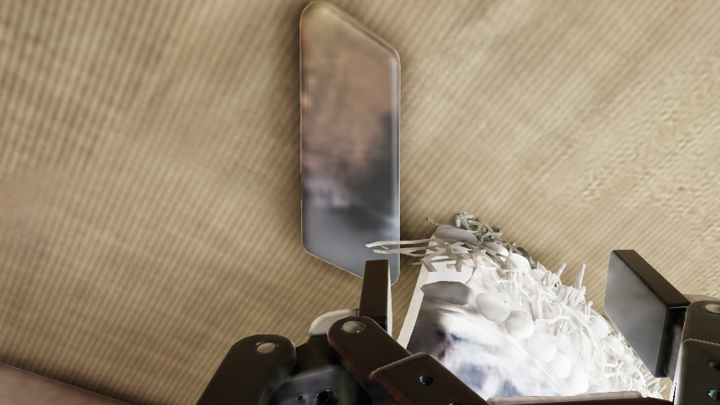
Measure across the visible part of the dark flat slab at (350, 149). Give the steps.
Actual size: about 12.3 cm
Endpoints: (350, 14), (350, 272)
Apparent size = 272 - 14 = 258 px
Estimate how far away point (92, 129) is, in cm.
24.6
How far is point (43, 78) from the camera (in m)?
0.231
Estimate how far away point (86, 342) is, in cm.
32.5
